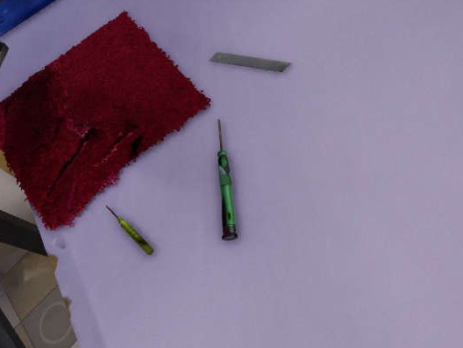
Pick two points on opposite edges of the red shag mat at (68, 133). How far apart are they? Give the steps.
Actual span: about 26.3 cm
Edge pixels: (16, 179), (163, 51)
Apparent span = sqrt((163 - 16)^2 + (179 - 51)^2) = 195 px
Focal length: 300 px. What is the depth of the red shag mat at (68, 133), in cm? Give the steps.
Distance = focal length * actual span / apparent span = 300 * 26.3 / 195 = 40.5 cm
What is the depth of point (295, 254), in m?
0.27
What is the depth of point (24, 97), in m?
0.46
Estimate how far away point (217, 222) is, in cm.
30.1
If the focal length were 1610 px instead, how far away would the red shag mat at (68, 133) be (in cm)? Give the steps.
Distance = focal length * actual span / apparent span = 1610 * 26.3 / 195 = 217.1 cm
